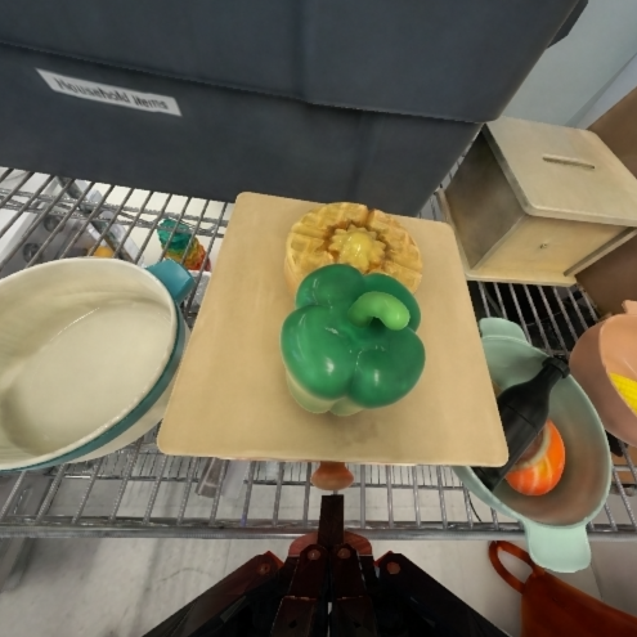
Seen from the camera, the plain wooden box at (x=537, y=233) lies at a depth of 25.1 cm.
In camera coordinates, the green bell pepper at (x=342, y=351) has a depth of 7.9 cm.
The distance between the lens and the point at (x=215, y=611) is 10.3 cm.
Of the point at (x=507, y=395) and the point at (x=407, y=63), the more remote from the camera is the point at (x=507, y=395).
